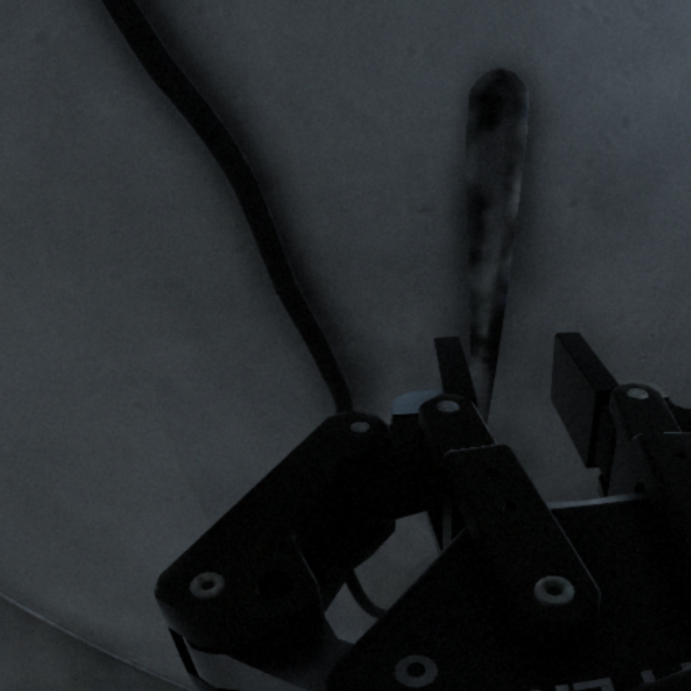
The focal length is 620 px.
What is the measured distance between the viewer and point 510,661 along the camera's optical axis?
6.7 cm

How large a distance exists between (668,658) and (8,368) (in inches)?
8.82

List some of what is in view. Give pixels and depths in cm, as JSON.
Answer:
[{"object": "metal spoon", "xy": [495, 225], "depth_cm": 15.9}]

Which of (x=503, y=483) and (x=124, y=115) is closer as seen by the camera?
(x=503, y=483)

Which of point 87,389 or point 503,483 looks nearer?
point 503,483

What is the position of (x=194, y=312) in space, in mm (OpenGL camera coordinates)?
(-48, 10, -190)

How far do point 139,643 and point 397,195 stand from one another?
0.46 m

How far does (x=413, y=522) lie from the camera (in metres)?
0.29

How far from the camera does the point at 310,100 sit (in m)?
0.14

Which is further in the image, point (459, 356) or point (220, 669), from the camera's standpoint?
point (459, 356)

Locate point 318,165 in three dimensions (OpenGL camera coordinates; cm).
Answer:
(-0.7, 4.6, -15.3)

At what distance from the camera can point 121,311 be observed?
189 millimetres

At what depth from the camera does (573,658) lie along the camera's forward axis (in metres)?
0.07

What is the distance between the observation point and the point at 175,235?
0.552 feet

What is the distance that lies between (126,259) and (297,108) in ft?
0.23

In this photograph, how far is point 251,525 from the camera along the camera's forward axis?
0.09 m

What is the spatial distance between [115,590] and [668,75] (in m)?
0.40

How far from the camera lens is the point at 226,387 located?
0.709ft
